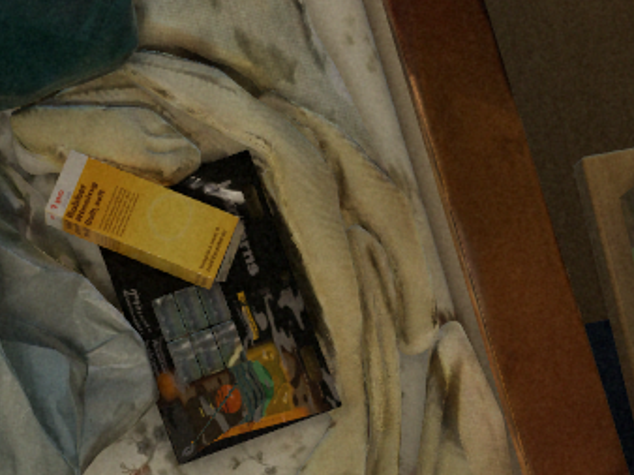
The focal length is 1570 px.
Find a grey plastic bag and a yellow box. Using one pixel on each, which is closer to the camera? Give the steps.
Grey plastic bag: pixel (10, 408), depth ≈ 98.7 cm
Yellow box: pixel (179, 233), depth ≈ 109.8 cm
Compare the depths: 98.7 < 109.8
Closer to the camera: grey plastic bag
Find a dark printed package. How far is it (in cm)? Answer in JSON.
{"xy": [250, 363], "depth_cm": 112.9}
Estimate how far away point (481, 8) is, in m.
1.058
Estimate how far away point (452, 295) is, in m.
1.181
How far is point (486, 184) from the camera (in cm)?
104.2
